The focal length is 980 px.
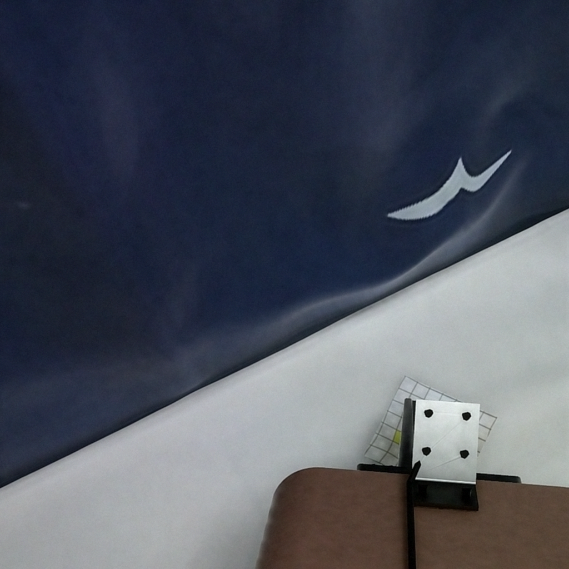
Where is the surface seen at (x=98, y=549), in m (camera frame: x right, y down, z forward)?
(-0.103, 0.146, 0.541)

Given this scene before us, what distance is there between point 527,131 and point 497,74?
3.11 inches

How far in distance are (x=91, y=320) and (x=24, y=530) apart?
0.184 meters

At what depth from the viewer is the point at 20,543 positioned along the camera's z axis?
0.544m

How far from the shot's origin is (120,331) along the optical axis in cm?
43.9

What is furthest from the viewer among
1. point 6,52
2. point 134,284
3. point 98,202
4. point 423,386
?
point 423,386

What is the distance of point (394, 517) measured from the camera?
396 mm

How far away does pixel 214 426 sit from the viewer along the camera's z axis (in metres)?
0.567

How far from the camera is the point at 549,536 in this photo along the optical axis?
38.7 cm

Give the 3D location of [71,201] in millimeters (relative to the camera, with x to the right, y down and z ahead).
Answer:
(-75, -29, 347)

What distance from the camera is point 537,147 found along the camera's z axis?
0.568 meters

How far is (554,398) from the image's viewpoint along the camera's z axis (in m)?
0.565

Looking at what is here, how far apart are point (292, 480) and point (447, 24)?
0.208 m

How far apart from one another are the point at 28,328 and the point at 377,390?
23.0cm

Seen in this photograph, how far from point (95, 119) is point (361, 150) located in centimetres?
16.1

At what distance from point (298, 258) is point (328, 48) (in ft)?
0.477

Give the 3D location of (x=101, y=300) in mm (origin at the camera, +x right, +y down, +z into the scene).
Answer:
(-77, 7, 412)

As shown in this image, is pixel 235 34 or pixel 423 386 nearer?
pixel 235 34

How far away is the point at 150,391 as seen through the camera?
0.542m

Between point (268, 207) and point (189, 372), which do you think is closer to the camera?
point (268, 207)

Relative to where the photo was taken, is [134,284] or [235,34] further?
[134,284]

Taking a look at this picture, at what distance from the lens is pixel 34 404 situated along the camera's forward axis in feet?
1.593

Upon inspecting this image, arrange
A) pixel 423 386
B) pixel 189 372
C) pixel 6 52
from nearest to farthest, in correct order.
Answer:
pixel 6 52, pixel 189 372, pixel 423 386
